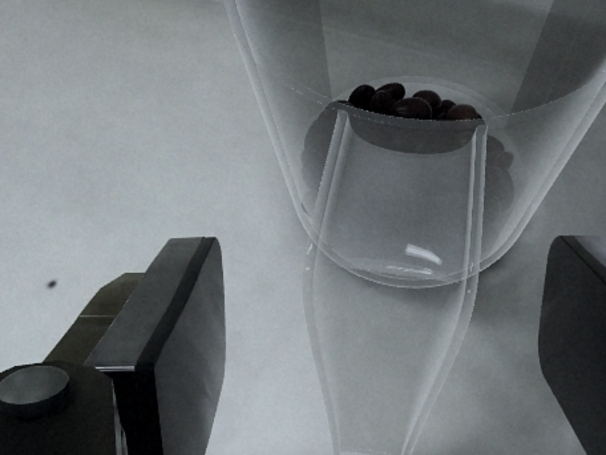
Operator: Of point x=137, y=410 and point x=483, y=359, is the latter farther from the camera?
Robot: yes
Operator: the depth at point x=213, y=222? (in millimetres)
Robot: 206
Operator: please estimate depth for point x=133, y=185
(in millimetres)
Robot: 214
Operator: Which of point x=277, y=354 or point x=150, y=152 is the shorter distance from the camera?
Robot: point x=277, y=354
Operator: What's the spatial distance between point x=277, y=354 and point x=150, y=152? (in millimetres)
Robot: 77
